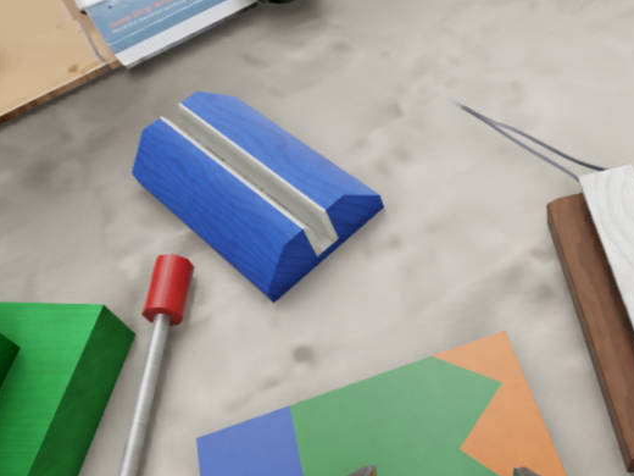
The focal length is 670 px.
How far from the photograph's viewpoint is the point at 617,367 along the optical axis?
205mm

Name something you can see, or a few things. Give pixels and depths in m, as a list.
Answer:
- bar [616, 271]: 0.216 m
- slotted block [260, 170]: 0.306 m

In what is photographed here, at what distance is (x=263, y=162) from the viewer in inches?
12.00

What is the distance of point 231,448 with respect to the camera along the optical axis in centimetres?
24.6

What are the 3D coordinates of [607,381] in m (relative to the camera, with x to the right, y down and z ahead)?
(0.096, 0.047, 0.205)

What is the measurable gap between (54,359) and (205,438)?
0.211 feet

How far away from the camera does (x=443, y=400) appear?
0.230 m

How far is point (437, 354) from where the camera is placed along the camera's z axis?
242 millimetres

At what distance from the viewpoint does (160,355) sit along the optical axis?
0.277 meters

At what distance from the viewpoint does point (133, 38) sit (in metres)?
0.425

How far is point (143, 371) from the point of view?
272 millimetres

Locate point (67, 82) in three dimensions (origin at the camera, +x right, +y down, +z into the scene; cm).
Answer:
(-13.2, -8.3, 42.0)

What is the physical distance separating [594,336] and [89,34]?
0.352m

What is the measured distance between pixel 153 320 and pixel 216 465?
74mm
